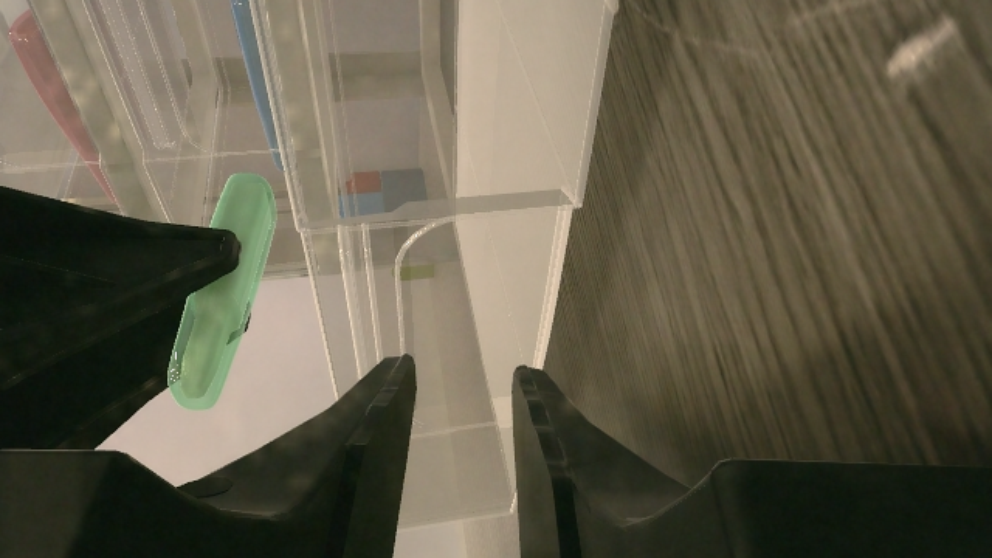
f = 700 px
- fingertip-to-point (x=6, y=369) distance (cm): 12.0
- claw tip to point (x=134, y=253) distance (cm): 12.2
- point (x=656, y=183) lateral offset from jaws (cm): 3.6 right
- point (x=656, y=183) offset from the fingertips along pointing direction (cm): 1.1
